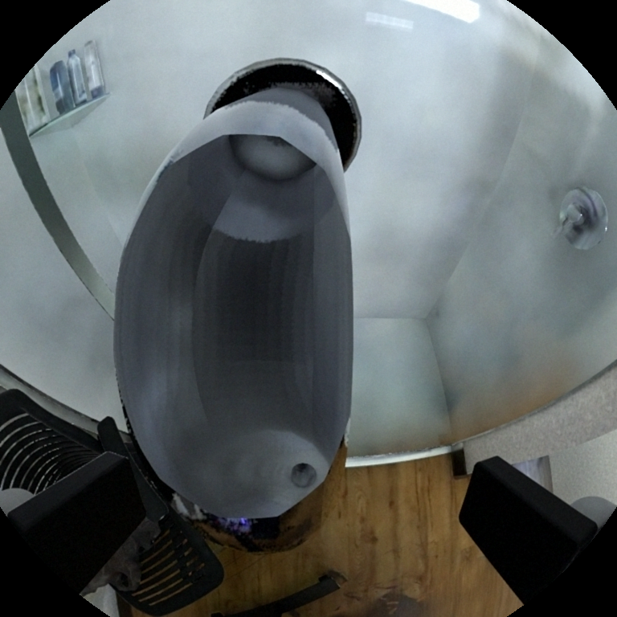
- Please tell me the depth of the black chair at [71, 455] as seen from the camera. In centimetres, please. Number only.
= 32.2
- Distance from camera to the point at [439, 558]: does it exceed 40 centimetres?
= yes
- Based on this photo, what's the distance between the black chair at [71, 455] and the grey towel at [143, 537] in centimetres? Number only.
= 29.6
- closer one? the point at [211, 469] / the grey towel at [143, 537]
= point at [211, 469]
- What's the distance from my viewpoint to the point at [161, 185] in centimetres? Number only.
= 2.0
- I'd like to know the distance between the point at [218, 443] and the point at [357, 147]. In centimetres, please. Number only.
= 5.5
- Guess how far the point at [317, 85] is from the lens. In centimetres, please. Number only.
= 3.0
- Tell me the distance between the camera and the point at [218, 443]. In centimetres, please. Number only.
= 3.2
